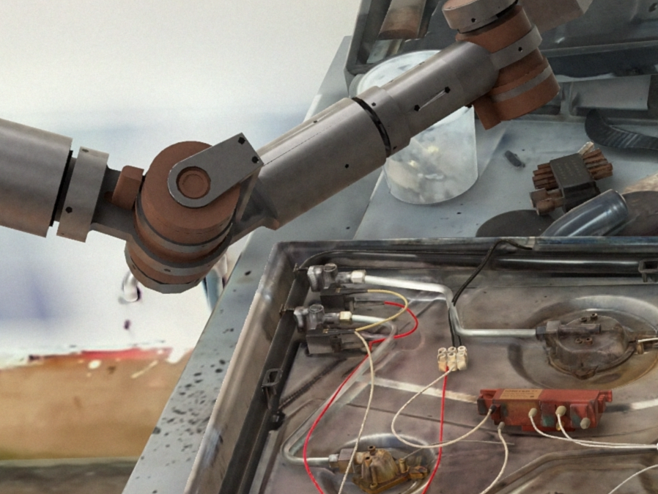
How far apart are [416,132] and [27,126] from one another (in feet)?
1.003

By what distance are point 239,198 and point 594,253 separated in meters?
0.472

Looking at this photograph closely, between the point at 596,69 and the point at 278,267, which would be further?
the point at 596,69

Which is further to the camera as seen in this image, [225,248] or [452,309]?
[452,309]

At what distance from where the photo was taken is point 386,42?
113.06 inches

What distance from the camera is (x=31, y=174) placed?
211.5cm

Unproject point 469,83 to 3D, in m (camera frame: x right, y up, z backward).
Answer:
(0.105, 0.122, -2.278)

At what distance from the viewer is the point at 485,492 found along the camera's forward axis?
2.280m

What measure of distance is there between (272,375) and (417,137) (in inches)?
14.42

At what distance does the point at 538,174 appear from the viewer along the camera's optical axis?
2730mm

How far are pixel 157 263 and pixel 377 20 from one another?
84.6 cm

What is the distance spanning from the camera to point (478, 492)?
232.5 cm

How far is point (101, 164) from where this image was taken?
213.3 cm

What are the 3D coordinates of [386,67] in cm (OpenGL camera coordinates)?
(5.3, 16.4, -278.6)

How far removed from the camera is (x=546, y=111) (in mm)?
2846

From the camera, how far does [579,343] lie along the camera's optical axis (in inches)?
96.45

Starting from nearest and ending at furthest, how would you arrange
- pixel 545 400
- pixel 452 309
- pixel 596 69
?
pixel 545 400 < pixel 452 309 < pixel 596 69

